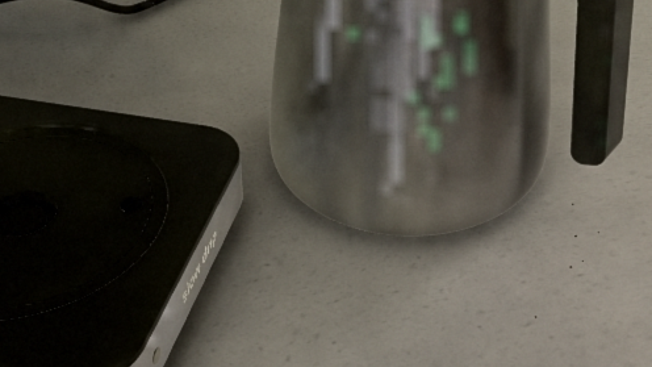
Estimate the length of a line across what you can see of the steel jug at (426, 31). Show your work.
Real size ≈ 17.0 cm
Edge pixels: (278, 20), (630, 48)
Size in pixels = √((630 − 278)² + (48 − 20)²) = 353 px
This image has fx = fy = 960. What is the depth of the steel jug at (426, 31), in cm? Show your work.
Depth = focal length × real size ÷ size in pixels = 960 × 17.0 ÷ 353 = 46.2 cm
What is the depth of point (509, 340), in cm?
43.5
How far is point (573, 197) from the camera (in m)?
0.520
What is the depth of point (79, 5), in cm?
70.8
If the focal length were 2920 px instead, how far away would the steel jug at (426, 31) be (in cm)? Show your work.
Depth = focal length × real size ÷ size in pixels = 2920 × 17.0 ÷ 353 = 140.6 cm
